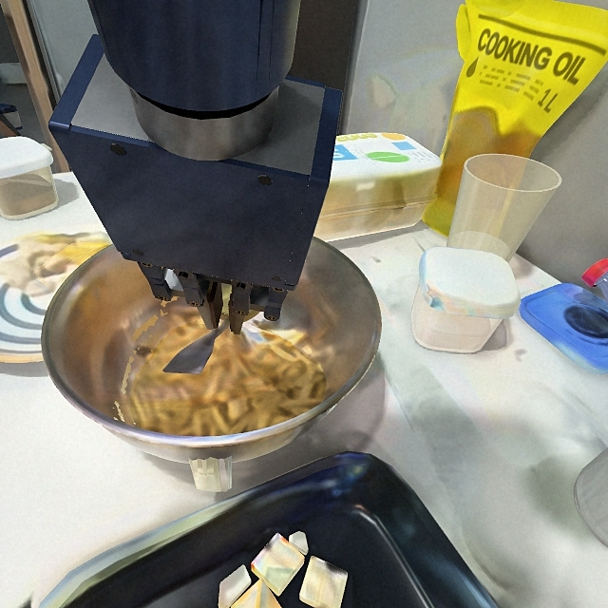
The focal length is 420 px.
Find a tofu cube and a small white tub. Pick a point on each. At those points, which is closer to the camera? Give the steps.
Tofu cube: at (288, 559), depth ≈ 24.1 cm
Small white tub: at (470, 292), depth ≈ 34.8 cm
Compare the depths: 24.1 < 34.8
Closer to the camera: tofu cube
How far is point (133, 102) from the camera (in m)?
0.113
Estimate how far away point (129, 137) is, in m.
0.119
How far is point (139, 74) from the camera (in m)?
0.093
